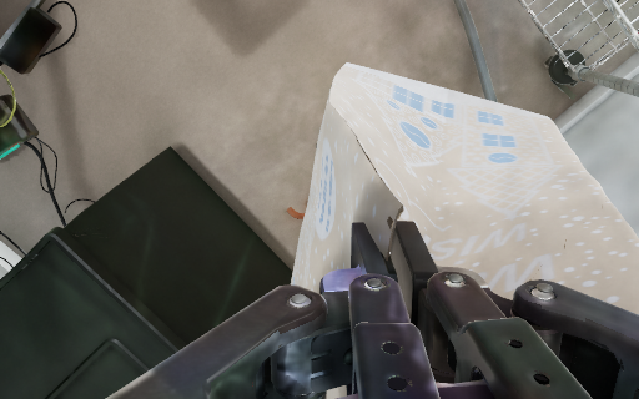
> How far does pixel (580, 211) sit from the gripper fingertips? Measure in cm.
12.9 cm
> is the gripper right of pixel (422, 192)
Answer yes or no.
No
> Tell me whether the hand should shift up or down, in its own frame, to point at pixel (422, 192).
Down
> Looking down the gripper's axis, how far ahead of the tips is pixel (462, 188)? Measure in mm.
137 mm
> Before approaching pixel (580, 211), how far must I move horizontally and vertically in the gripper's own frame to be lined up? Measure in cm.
Right by 10.5 cm; down by 1.8 cm
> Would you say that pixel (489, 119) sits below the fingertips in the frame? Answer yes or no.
No
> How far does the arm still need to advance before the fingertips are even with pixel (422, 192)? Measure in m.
0.123 m
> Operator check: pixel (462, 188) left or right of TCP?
Right
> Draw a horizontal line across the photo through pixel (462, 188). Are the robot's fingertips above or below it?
Below
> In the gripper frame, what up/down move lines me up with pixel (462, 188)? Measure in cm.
Down by 2.9 cm
